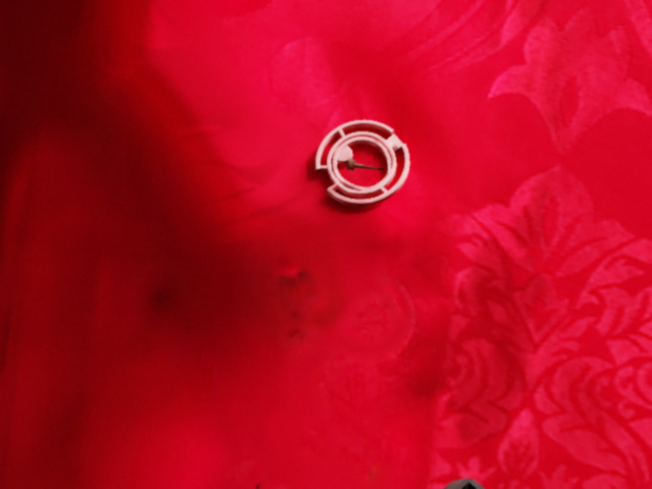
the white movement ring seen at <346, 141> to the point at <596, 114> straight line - 8 cm
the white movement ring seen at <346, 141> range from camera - 80 cm
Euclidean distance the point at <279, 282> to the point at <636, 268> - 11 cm
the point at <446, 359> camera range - 77 cm
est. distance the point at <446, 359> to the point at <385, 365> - 2 cm
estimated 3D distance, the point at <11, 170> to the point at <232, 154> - 7 cm
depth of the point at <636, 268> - 78 cm
